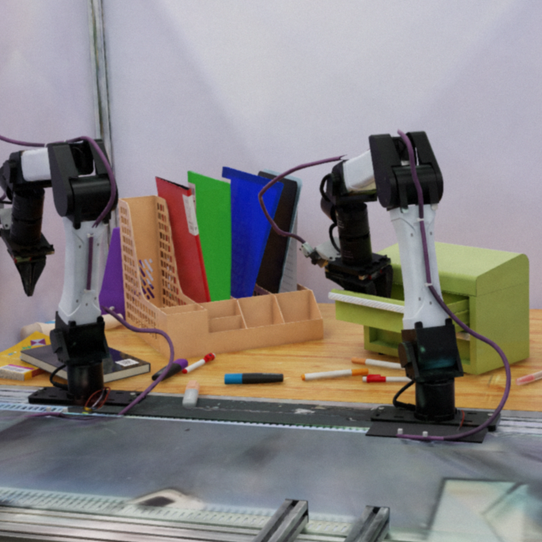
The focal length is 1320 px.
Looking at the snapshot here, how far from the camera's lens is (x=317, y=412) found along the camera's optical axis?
2.18m

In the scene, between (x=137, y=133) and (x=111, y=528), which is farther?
(x=137, y=133)

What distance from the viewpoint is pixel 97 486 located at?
6.175ft

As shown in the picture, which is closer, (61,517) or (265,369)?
(61,517)

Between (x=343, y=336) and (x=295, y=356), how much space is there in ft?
0.56

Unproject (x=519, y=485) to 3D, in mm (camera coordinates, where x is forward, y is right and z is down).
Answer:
(1824, 342, 294)

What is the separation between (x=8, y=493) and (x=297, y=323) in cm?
89.4

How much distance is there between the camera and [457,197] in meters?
2.84

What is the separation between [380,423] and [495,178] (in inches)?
34.75

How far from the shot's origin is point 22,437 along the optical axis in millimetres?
2111

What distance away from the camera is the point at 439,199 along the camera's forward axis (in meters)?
2.12

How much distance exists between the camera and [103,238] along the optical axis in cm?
307.9

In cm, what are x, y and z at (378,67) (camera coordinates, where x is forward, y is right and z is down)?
(283.1, 22.9, -43.6)

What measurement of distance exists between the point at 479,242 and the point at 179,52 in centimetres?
78.9

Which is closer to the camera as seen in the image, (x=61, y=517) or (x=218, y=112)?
(x=61, y=517)

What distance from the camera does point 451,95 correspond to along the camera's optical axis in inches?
110.09

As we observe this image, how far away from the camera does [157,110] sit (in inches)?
118.34
